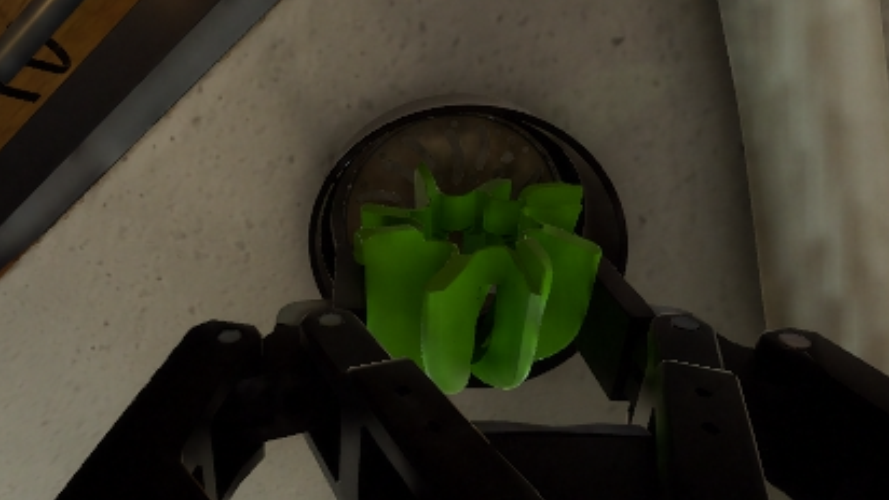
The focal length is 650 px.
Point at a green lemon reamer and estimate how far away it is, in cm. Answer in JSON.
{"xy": [559, 276], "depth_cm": 15.5}
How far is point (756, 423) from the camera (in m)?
0.12
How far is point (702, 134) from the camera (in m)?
0.20
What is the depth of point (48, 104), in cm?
23.7
